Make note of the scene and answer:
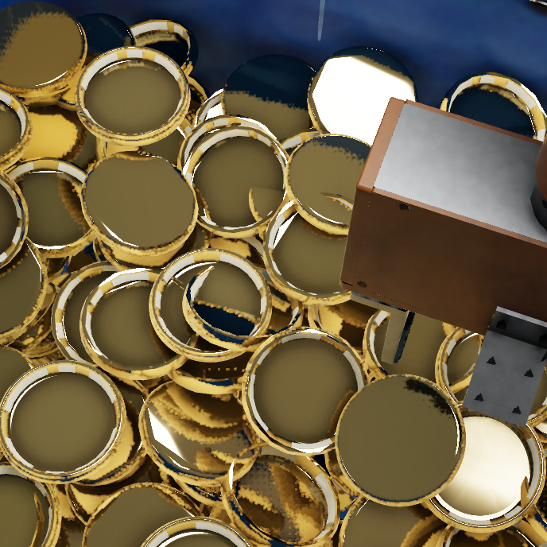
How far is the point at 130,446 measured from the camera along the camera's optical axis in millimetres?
679

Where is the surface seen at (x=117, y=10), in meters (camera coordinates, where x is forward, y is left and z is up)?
(0.825, 0.102, 0.172)

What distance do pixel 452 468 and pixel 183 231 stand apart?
20.2 cm

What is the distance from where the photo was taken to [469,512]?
0.639 m

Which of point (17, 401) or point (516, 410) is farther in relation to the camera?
point (17, 401)

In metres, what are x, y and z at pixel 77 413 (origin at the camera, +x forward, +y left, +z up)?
(0.663, 0.103, -0.074)

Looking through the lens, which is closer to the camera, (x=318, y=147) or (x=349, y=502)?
(x=318, y=147)

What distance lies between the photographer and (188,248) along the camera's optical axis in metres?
0.718

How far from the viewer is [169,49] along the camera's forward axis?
0.803 metres

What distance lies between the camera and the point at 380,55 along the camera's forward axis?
754 millimetres

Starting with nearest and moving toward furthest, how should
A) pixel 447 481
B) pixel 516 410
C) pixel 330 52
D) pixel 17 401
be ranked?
pixel 516 410, pixel 447 481, pixel 17 401, pixel 330 52

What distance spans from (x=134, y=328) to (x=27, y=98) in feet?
0.597

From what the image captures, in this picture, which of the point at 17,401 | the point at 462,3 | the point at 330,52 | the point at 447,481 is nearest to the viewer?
the point at 447,481

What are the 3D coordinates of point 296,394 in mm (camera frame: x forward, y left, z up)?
(661, -12, -64)

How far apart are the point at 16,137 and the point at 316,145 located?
0.570 feet

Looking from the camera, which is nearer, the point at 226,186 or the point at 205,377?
the point at 205,377

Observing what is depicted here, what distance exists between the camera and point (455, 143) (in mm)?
475

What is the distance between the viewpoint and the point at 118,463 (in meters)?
0.677

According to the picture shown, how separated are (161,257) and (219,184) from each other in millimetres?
58

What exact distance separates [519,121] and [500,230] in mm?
300

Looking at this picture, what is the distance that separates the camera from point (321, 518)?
2.200 ft

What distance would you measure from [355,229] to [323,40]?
1.020 ft

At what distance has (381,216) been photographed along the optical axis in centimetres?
47.8
